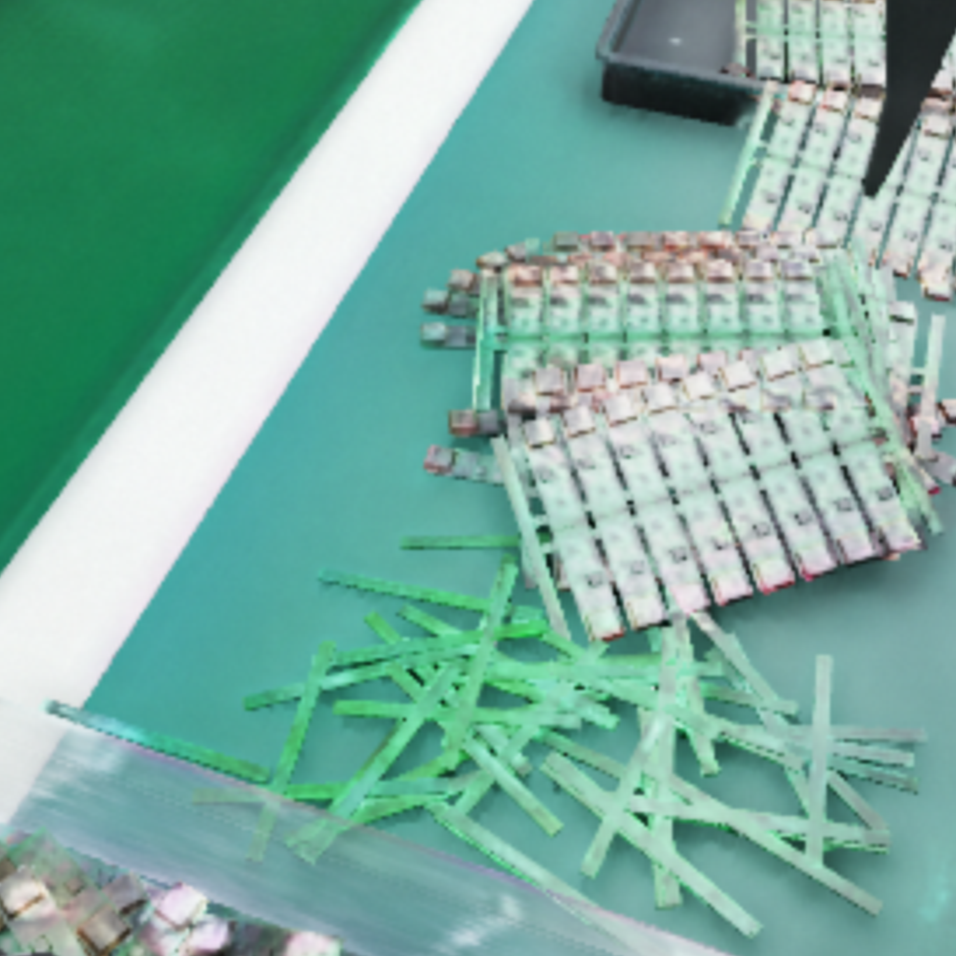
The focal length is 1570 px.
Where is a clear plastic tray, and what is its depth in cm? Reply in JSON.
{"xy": [166, 800], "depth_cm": 34.9}
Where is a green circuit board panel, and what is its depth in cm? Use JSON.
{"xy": [684, 460], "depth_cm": 43.6}
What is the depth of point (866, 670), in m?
0.411
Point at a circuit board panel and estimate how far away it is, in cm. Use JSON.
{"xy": [803, 1], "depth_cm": 60.7}
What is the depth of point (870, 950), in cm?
35.6
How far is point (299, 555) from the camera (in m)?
0.435
